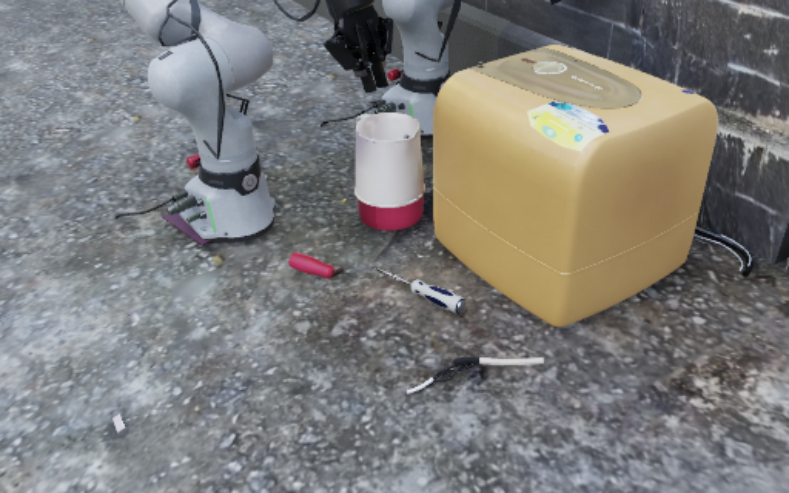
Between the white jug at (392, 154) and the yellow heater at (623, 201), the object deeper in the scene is the white jug.
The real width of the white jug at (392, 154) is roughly 13.2 cm.
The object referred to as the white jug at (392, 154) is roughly 20.5 cm long.
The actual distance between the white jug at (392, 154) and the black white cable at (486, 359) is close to 46.8 cm.
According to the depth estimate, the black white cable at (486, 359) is 118.7 cm from the camera.
